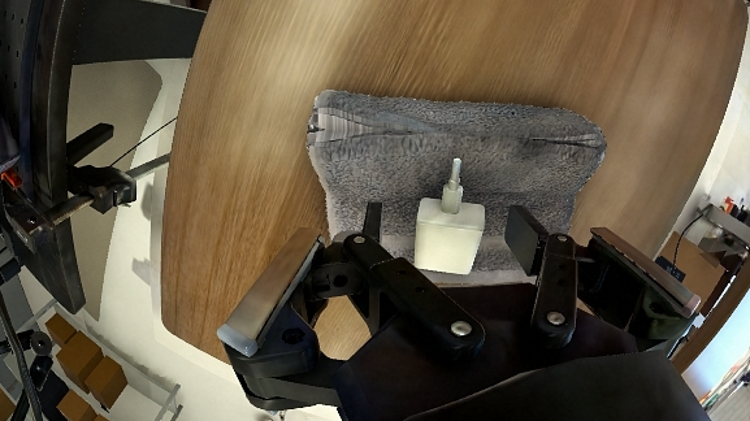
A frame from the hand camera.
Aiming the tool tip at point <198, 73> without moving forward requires 171 millimetres left and 82 millimetres up.
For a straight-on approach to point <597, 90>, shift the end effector 121 millimetres right and 71 millimetres up.
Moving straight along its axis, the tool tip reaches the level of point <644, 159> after 49 millimetres.
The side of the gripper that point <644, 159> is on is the right.
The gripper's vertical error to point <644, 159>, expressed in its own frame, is 20 millimetres up.
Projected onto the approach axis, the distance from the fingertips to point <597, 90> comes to 50 millimetres.
